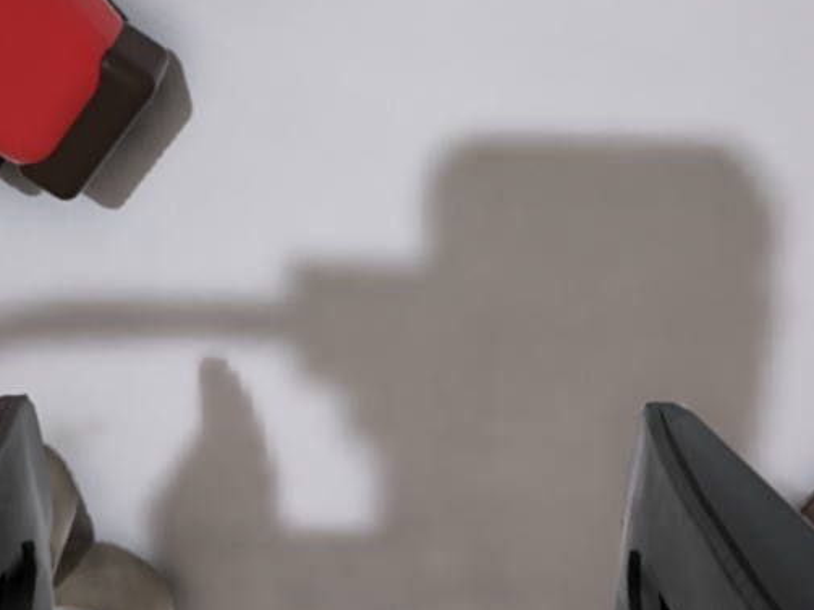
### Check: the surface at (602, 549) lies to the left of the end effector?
no

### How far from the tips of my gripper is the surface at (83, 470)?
8.6cm

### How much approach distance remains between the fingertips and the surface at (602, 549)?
4.9cm

